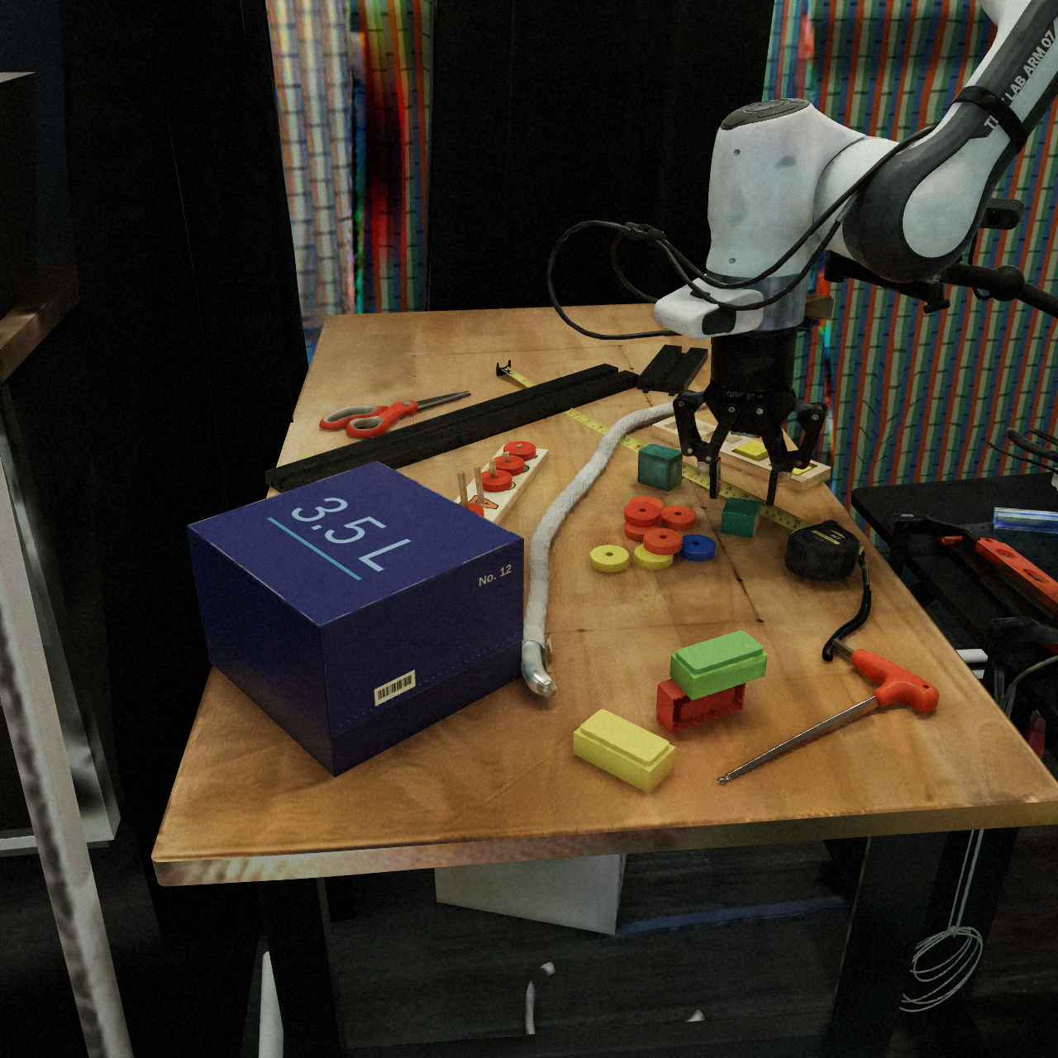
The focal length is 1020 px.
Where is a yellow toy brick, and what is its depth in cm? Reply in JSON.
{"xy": [626, 743], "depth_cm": 69.3}
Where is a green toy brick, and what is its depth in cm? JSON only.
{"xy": [687, 668], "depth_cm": 72.2}
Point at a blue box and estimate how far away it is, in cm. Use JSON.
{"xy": [364, 579], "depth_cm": 69.5}
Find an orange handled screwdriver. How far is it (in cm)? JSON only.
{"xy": [901, 686], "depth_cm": 75.8}
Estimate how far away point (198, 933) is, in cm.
159.8
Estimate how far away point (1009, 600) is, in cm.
111.9
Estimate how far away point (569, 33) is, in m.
1.643
